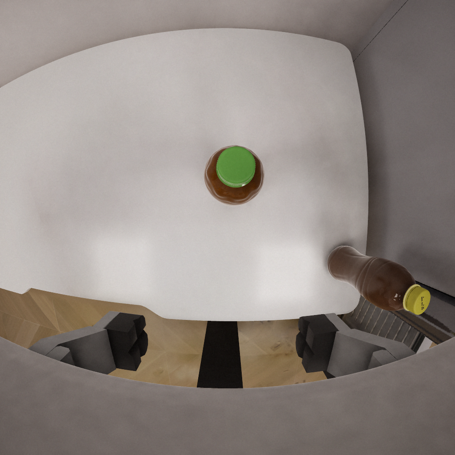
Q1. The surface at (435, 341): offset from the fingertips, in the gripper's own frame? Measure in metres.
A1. Right: 0.284 metres / down: 0.121 metres / forward: 0.093 metres.

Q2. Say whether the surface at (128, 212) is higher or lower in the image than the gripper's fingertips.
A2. Higher.

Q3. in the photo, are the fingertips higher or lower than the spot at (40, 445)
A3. Higher.

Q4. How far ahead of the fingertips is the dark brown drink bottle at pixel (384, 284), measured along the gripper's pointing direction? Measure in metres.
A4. 0.133 metres.

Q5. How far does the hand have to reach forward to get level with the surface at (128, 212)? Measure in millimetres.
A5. 310 millimetres.

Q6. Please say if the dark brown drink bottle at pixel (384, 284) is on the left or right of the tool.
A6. Right.

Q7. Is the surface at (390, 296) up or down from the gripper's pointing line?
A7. Down.

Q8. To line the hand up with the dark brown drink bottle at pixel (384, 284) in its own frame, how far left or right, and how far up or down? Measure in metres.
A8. Right: 0.191 metres / down: 0.038 metres.

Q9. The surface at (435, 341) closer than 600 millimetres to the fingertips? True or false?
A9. True.

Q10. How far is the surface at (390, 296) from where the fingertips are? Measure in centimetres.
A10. 23.4 centimetres.

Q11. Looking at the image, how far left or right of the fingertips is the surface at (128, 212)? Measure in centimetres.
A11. Left: 17.5 centimetres.

